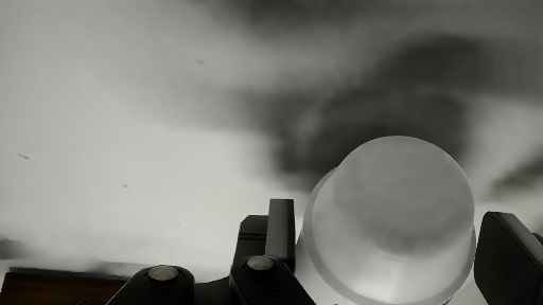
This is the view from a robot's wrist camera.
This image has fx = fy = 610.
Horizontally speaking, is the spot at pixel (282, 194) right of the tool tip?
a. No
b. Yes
a
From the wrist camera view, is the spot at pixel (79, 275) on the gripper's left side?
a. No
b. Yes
b
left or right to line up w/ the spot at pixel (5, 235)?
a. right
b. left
b
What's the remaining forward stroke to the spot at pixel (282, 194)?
1.1 centimetres.
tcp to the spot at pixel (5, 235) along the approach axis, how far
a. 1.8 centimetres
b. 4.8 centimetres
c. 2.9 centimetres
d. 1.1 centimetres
b
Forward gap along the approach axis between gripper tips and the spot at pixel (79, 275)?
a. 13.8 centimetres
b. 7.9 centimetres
b
